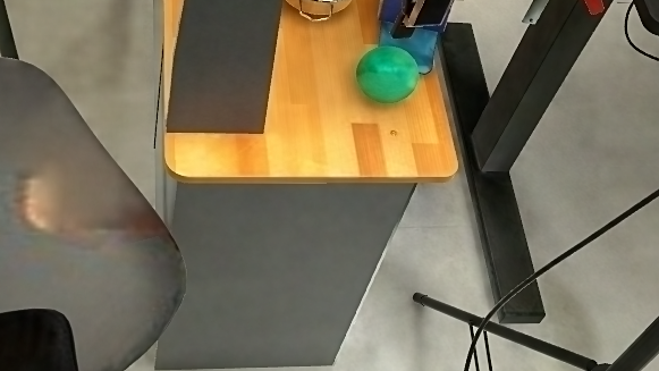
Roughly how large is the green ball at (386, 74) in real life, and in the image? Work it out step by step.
Actual size ≈ 6.3 cm
Edge pixels: (356, 74), (418, 74)
Size in pixels = 418 − 356 = 62 px
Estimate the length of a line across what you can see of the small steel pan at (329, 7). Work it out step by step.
Actual size ≈ 6.5 cm
Edge pixels: (287, 2), (344, 7)
Size in pixels = √((344 − 287)² + (7 − 2)²) = 57 px
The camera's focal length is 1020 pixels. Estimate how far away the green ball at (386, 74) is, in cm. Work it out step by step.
Distance = focal length × actual size ÷ size in pixels = 1020 × 6.3 ÷ 62 = 103.6 cm
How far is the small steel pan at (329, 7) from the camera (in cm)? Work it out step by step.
Distance = focal length × actual size ÷ size in pixels = 1020 × 6.5 ÷ 57 = 116.3 cm
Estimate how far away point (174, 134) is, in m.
1.01
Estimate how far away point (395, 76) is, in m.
1.03
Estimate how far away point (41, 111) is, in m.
1.12
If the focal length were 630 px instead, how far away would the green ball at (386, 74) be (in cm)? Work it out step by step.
Distance = focal length × actual size ÷ size in pixels = 630 × 6.3 ÷ 62 = 64.0 cm
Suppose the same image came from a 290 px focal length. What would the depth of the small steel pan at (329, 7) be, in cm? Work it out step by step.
Distance = focal length × actual size ÷ size in pixels = 290 × 6.5 ÷ 57 = 33.1 cm
